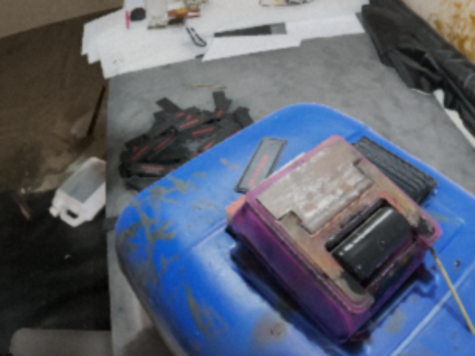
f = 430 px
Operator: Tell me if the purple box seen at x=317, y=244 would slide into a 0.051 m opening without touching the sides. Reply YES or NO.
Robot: NO
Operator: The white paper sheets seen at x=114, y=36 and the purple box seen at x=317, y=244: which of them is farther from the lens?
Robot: the white paper sheets
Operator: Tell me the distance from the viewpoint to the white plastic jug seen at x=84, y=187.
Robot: 146.2 cm
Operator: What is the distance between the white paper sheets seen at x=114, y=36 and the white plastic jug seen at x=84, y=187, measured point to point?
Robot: 70.3 cm
